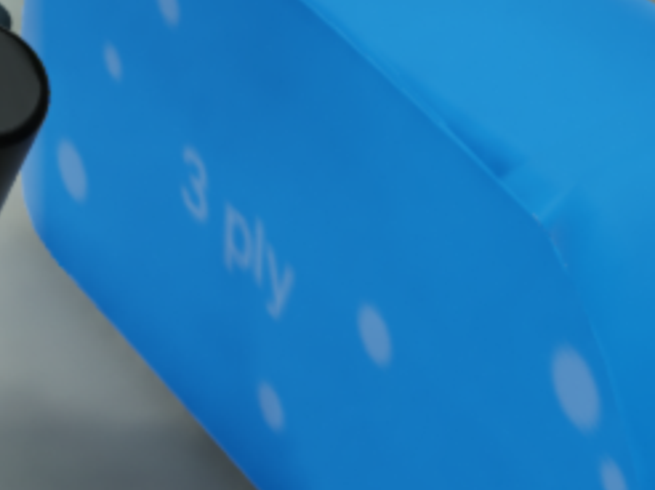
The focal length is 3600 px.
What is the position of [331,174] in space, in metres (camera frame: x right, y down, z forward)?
(0.000, -0.008, 0.387)

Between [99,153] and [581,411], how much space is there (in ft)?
0.34

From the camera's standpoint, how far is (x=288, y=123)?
1.286ft

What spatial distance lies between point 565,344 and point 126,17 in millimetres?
89

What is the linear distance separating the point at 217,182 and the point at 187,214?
1.1 centimetres

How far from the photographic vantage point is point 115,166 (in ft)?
1.43

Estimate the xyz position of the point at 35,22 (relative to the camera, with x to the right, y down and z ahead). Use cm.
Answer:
(-3.6, -2.7, 44.4)

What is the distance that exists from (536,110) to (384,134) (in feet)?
0.06

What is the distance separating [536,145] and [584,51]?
1.7 centimetres

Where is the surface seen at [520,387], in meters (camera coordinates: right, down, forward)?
(0.020, 0.014, 0.364)

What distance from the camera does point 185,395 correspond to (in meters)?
0.44

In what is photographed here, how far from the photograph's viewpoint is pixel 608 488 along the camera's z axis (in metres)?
0.35

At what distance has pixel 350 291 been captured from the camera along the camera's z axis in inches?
15.41

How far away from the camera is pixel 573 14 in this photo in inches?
14.88

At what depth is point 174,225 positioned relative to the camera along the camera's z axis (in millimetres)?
426

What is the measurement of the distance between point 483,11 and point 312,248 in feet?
0.12

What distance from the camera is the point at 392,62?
1.216 ft

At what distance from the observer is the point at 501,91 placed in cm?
36.7
